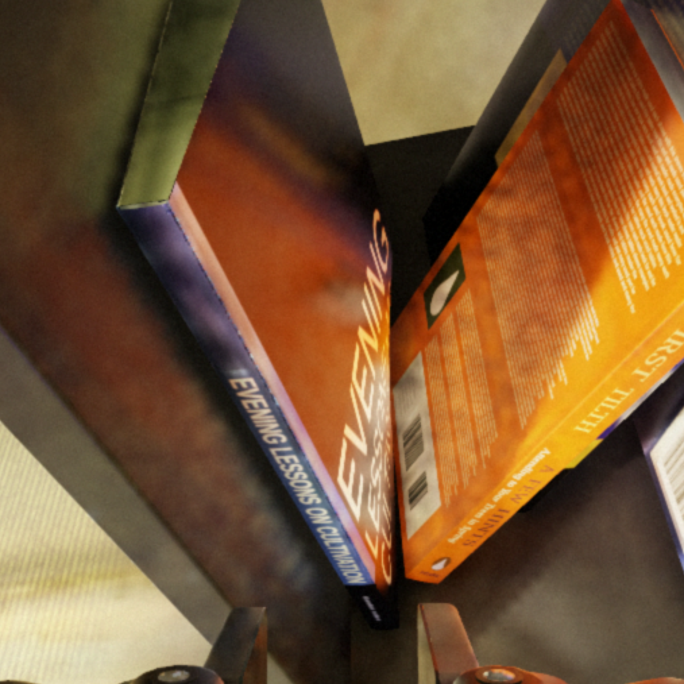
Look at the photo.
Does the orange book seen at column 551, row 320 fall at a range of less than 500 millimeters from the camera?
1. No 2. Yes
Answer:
2
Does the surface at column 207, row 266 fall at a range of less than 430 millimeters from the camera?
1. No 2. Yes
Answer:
2
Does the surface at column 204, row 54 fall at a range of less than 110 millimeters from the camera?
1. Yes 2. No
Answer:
2
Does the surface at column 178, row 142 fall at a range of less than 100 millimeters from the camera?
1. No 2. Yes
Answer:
1
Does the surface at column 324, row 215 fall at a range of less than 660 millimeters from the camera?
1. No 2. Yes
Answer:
2
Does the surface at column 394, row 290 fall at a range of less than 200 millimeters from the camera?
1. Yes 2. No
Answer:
2
